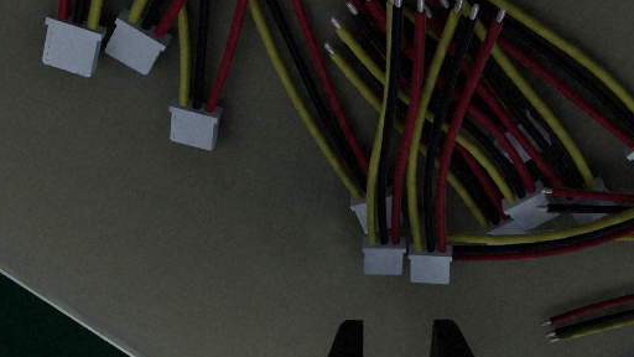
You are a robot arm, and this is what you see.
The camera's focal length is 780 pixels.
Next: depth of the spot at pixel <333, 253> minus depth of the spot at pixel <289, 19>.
0.03 metres.
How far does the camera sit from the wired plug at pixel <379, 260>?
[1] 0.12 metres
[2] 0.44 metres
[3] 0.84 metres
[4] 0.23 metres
1
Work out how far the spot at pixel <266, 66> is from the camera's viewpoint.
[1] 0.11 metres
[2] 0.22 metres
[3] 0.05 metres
1
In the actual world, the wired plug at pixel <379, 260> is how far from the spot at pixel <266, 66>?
0.04 metres.
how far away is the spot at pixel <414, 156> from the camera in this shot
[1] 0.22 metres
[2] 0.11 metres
2
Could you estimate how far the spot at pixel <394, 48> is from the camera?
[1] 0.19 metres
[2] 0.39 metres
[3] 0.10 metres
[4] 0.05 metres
3
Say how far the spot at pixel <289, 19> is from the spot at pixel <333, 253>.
0.04 metres.
